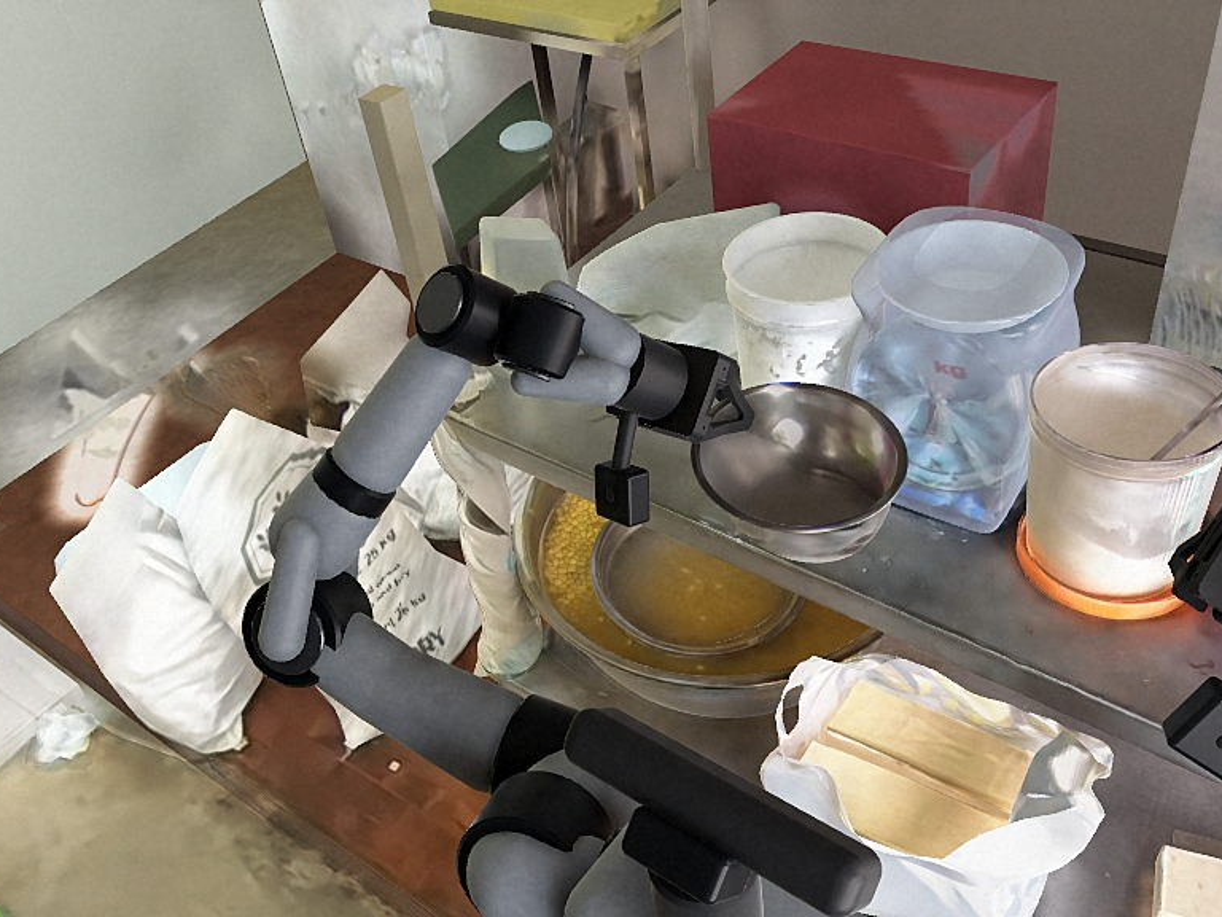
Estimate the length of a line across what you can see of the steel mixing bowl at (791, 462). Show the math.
Physical size ≈ 13.9 cm
Edges: (743, 532), (866, 401)
Size in the image = √((866 - 743)² + (532 - 401)²) = 180 px
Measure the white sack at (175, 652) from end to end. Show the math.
Physical size ≈ 52.1 cm
Edges: (90, 521), (237, 748)
Size in the image = √((237 - 90)² + (748 - 521)²) = 270 px
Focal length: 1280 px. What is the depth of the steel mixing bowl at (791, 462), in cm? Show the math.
Depth = focal length × physical size / size in the image = 1280 × 13.9 / 180 = 98.8 cm
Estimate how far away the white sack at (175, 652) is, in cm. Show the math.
Depth = focal length × physical size / size in the image = 1280 × 52.1 / 270 = 247.0 cm
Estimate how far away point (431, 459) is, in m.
2.592
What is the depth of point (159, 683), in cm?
238.8
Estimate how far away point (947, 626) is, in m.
1.013
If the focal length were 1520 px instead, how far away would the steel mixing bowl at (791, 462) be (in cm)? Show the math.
Depth = focal length × physical size / size in the image = 1520 × 13.9 / 180 = 117.4 cm
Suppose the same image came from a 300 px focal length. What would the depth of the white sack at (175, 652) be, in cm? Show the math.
Depth = focal length × physical size / size in the image = 300 × 52.1 / 270 = 57.9 cm
